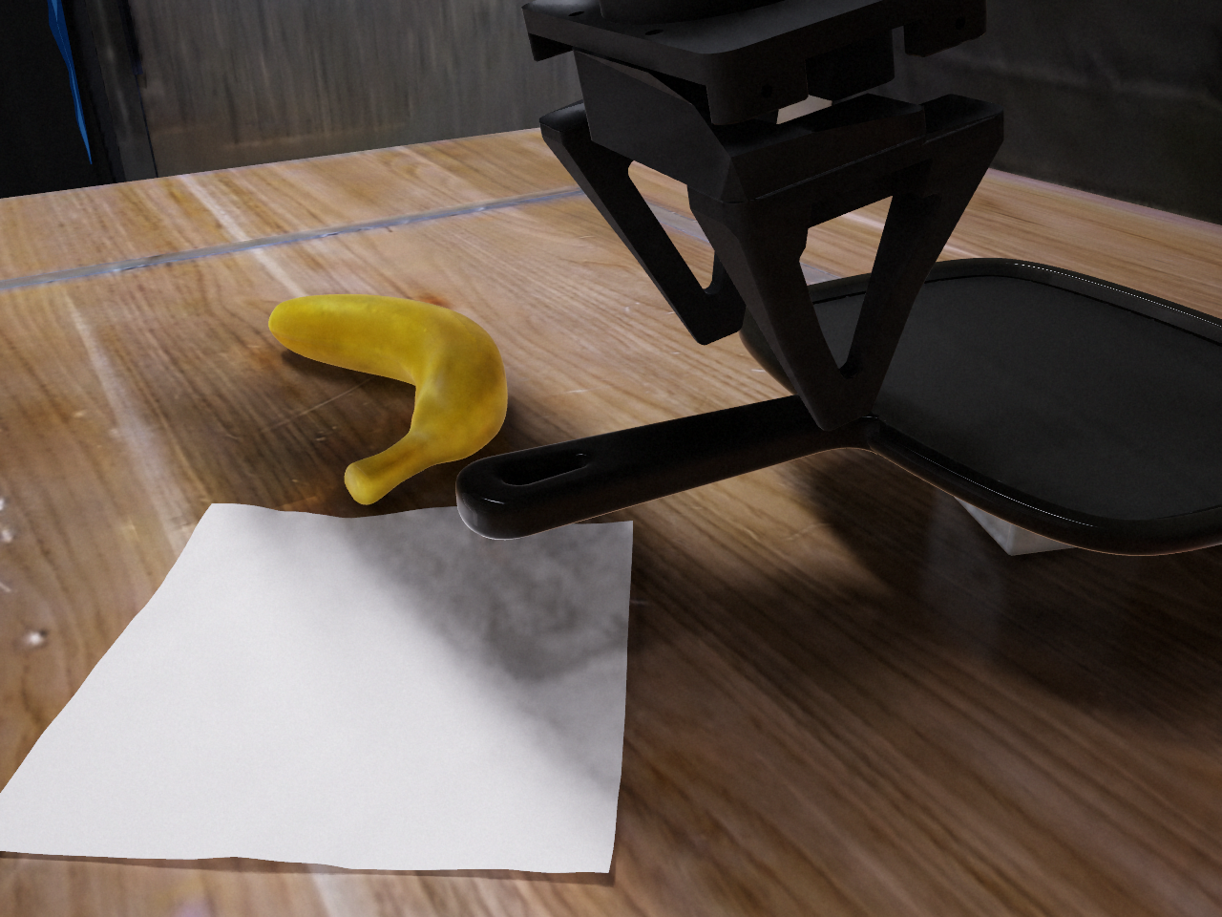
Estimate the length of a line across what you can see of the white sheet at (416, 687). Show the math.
Actual span ≈ 14.9 cm
Edge pixels: (89, 673), (625, 697)
Span in pixels = sqrt((625 - 89)^2 + (697 - 673)^2) = 537 px
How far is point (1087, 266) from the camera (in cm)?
60.0
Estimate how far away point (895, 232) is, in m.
0.25
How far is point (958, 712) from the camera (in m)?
0.28
